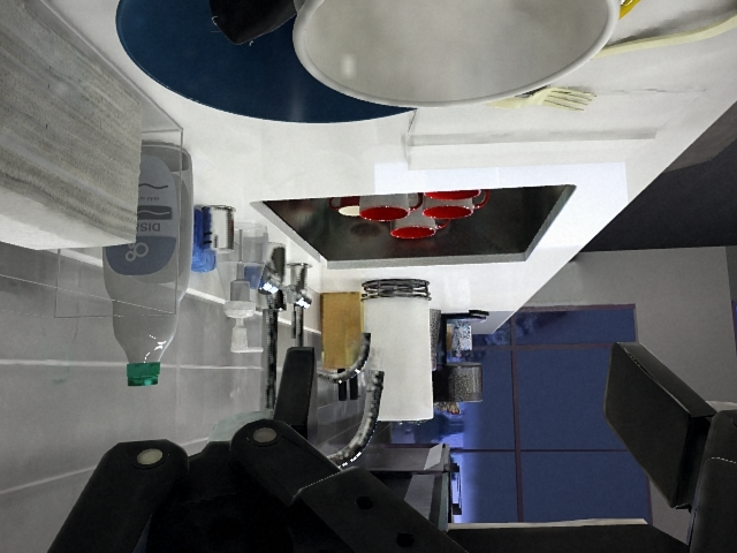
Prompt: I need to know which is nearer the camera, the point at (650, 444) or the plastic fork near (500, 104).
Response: The point at (650, 444).

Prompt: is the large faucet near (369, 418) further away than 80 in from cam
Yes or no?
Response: No.

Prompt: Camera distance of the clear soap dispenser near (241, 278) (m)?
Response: 0.921 m.

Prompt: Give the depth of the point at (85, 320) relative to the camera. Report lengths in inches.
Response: 25.7 in.

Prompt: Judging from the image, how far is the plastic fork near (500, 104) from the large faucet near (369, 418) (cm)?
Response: 76.0 cm.

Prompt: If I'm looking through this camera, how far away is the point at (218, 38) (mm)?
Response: 363 mm.

